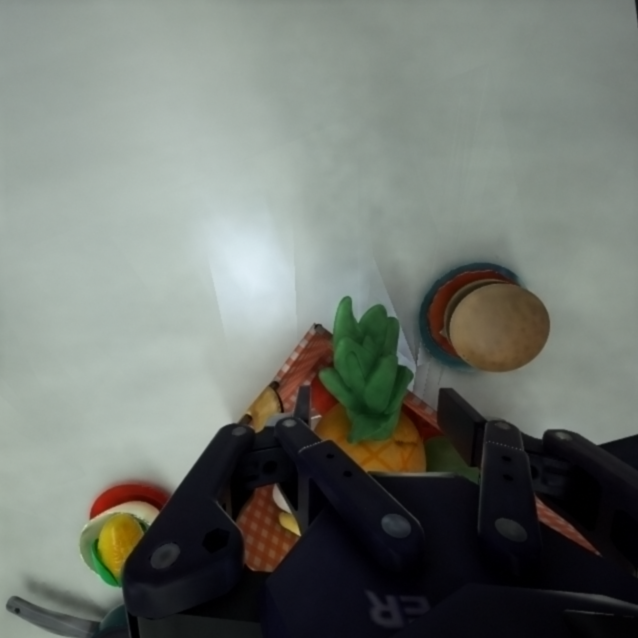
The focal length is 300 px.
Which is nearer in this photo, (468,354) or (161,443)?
(468,354)

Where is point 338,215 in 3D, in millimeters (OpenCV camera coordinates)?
(17, -92, 263)

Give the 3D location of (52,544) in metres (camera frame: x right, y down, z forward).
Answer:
(-0.300, 0.254, 0.334)

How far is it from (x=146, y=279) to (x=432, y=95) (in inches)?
11.60

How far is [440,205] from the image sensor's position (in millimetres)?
261

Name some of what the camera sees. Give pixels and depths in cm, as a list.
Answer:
- toy hamburger (486, 339): 21.5 cm
- teal frying pan (75, 630): 32.8 cm

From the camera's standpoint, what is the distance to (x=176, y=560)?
0.062 m

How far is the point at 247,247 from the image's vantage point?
10.58 inches

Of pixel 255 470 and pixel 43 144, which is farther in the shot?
pixel 43 144

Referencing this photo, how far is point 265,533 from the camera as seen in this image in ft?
0.795

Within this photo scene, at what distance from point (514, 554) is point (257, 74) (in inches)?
12.58

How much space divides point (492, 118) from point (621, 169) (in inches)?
4.79

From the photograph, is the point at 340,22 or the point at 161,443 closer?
the point at 340,22

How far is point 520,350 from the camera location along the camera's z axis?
0.213 m

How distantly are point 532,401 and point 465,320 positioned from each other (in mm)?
154

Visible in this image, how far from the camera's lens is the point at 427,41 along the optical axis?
236 millimetres

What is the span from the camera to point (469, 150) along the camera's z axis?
252 mm

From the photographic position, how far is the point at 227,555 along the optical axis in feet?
0.207
